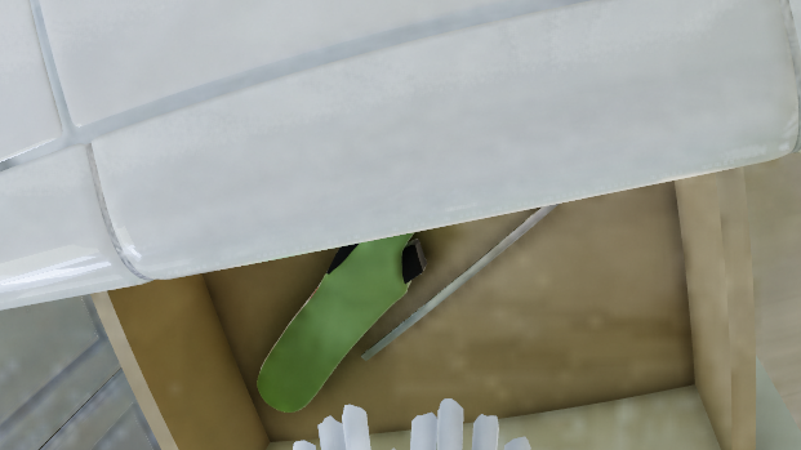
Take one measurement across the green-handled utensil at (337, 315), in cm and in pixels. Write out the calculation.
Actual size ~ 3.2 cm
Endpoints: (313, 294), (361, 336)
Size in the image = sqrt((361 - 313)**2 + (336 - 294)**2) = 64 px
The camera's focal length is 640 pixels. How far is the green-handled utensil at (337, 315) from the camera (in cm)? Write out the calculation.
Depth = focal length * actual size / size in the image = 640 * 3.2 / 64 = 32.0 cm
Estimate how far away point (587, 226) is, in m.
0.30
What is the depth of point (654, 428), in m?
0.30
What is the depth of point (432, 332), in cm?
33.3
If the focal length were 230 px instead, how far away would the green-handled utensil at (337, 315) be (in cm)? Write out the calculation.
Depth = focal length * actual size / size in the image = 230 * 3.2 / 64 = 11.5 cm
